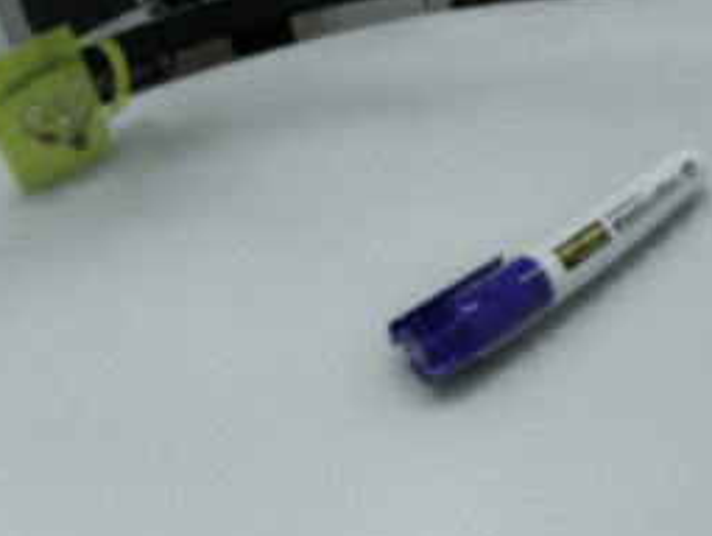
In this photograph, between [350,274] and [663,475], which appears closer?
[663,475]

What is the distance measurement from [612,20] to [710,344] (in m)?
0.37

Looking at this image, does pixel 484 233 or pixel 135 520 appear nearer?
pixel 135 520

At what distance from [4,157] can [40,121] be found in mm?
43

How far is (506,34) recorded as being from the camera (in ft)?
1.15

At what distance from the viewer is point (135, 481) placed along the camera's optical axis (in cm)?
10.2

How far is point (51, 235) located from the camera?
0.728ft

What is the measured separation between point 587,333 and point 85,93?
31.7 centimetres

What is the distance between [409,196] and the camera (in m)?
0.18

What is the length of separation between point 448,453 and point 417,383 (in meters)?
0.02

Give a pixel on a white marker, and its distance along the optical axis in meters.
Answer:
[590,255], 0.119 meters

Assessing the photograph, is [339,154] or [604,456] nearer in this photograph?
[604,456]

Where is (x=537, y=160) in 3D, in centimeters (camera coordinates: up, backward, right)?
(4.2, -18.6, 7.2)

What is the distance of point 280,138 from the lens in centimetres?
25.3

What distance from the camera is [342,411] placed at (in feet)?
0.36

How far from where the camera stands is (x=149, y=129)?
1.076ft

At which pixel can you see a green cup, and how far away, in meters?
[46,149], 0.269 meters

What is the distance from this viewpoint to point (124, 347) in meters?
0.14

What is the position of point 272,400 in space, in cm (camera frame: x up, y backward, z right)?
(-3.2, -11.7, -2.0)
